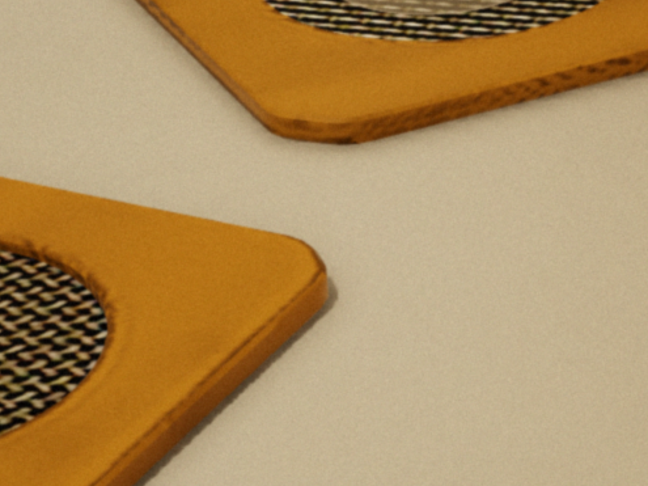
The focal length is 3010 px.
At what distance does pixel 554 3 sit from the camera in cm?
74.6

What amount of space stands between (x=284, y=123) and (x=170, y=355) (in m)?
0.11

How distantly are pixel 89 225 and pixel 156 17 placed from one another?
0.398 ft

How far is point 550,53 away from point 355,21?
56mm

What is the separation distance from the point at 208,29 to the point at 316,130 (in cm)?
5.9

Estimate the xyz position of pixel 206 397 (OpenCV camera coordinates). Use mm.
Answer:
(-23, 30, 587)

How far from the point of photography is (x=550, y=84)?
70.6 cm

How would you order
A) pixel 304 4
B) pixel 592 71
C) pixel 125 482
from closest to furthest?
pixel 125 482
pixel 592 71
pixel 304 4

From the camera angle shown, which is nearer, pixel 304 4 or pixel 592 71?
pixel 592 71

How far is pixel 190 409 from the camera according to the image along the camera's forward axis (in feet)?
1.91

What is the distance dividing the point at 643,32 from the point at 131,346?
7.07 inches

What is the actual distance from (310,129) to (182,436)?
130mm

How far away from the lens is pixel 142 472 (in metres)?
0.57

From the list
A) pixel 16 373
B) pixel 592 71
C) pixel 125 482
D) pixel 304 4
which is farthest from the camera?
pixel 304 4

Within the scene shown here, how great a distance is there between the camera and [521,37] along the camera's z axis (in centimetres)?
72.2

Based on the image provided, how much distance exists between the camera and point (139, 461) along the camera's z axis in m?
0.57

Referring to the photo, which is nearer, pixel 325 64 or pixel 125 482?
pixel 125 482

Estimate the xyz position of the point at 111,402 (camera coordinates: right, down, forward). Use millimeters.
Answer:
(-41, 31, 583)

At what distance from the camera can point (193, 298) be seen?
2.027 ft

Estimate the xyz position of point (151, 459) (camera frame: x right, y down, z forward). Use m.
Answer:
(-0.033, 0.041, 0.572)

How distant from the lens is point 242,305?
2.013 ft

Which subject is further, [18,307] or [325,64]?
[325,64]

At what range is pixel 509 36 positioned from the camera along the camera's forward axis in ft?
2.37
